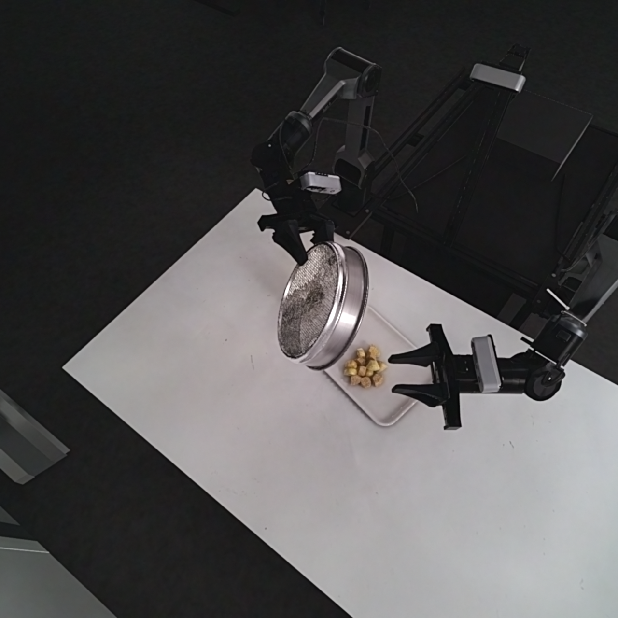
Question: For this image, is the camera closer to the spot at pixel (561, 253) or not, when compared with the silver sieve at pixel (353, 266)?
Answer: No

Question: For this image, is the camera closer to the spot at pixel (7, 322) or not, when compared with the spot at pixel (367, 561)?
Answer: No

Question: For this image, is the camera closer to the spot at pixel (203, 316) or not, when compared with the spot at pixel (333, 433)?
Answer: No

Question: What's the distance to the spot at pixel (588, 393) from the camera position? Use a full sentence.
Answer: The spot at pixel (588, 393) has a depth from the camera of 99.3 cm.

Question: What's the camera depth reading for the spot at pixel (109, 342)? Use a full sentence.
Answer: The distance between the lens and the spot at pixel (109, 342) is 108.2 cm.

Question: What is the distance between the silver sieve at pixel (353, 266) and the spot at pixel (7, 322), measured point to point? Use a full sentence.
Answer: Taking depth into account, the silver sieve at pixel (353, 266) and the spot at pixel (7, 322) are 190.9 cm apart.

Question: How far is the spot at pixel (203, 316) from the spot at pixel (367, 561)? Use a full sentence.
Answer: A string stretched from the spot at pixel (203, 316) to the spot at pixel (367, 561) would measure 63.3 cm.

